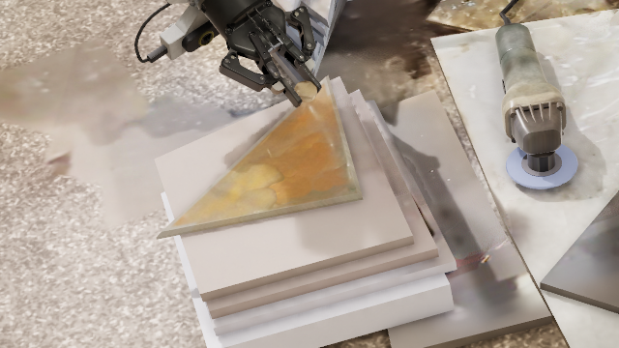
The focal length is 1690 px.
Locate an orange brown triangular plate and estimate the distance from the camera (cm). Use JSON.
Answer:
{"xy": [284, 164], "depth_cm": 215.7}

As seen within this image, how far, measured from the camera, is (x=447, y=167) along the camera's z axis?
2272 millimetres

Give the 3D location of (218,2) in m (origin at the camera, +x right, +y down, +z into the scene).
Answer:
(-0.112, -0.210, 2.066)

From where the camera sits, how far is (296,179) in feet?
7.019

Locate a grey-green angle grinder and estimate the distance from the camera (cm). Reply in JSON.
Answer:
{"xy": [531, 104], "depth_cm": 223.9}

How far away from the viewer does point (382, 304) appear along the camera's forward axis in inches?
81.84

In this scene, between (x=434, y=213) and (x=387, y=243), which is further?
(x=434, y=213)

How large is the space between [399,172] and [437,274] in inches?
5.84

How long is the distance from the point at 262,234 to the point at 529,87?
1.419ft

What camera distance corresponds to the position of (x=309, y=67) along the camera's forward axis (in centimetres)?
208.4

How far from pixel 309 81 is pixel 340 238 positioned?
197 mm

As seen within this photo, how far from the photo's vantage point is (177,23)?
2.146m

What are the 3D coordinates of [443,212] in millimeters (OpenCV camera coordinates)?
(176, 50, 2226)

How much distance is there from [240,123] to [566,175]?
43.7 cm

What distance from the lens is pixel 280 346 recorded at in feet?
6.886

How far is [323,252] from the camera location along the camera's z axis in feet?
6.795

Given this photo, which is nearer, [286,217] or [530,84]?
[286,217]

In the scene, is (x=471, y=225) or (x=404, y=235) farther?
(x=471, y=225)

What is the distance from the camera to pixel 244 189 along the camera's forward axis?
7.028 ft

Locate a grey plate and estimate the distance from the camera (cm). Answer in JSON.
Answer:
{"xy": [277, 252], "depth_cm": 208.3}
